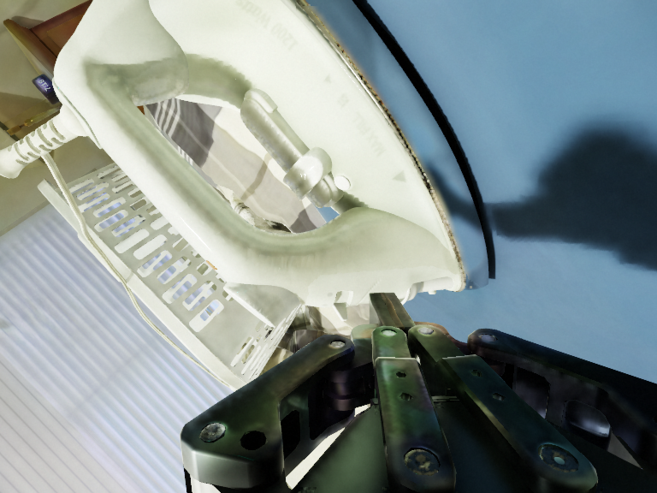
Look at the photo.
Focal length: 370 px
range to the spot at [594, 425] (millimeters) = 105
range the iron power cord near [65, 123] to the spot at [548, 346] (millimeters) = 301
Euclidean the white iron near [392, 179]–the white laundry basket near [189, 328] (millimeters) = 505
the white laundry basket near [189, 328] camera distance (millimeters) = 583
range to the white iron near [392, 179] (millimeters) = 182
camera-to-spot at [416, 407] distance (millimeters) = 81
